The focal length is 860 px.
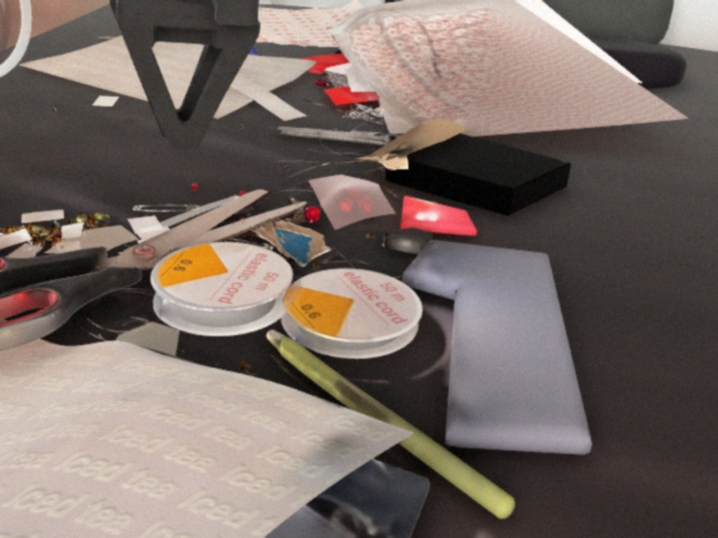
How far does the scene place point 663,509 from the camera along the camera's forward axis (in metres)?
0.30

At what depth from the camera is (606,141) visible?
25.11 inches

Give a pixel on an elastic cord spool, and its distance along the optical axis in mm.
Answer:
(365, 298), 389 mm

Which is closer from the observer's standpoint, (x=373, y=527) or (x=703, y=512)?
(x=373, y=527)

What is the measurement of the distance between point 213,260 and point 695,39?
74.2 cm

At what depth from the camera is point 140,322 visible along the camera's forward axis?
0.38m

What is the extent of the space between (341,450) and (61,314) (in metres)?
0.15

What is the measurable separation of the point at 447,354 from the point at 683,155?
34.0 centimetres

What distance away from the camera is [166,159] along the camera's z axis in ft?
1.80

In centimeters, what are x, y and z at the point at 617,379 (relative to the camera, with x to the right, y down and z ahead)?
(11.1, 4.7, 36.7)

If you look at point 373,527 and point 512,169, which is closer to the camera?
point 373,527

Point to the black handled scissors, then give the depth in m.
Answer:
(60, 290), 0.363 m

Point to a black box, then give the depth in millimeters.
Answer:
(484, 172), 517 millimeters

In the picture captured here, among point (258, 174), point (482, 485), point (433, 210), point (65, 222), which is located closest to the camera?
point (482, 485)

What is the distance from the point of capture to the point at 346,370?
35.9cm

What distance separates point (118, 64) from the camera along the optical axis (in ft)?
2.36

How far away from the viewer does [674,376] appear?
372 millimetres

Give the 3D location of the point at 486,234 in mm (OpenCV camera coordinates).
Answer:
(72, -19, 483)

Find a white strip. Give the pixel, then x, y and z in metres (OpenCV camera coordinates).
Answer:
(278, 111), at (-0.059, -0.117, 0.634)

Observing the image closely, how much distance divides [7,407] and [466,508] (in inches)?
6.42

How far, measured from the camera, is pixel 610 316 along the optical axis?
0.41 metres
